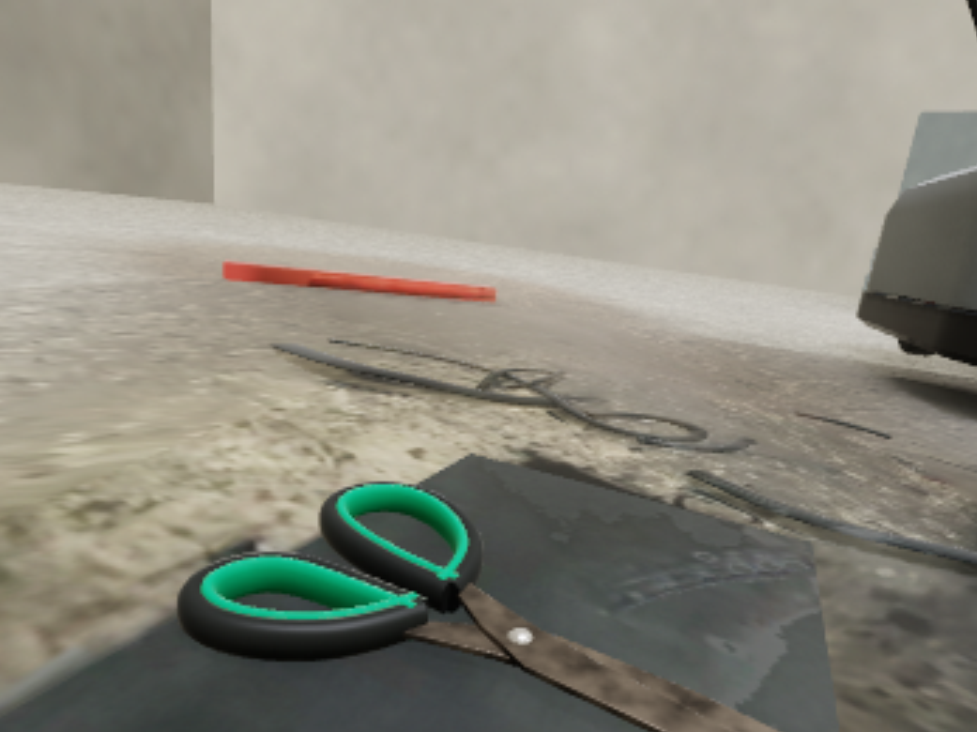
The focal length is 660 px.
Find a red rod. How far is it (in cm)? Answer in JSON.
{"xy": [246, 274], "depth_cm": 90.7}
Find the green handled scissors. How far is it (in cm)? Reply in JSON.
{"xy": [572, 668], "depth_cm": 17.4}
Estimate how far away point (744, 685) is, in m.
0.190
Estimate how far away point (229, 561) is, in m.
0.196
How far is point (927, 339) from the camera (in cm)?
73.3
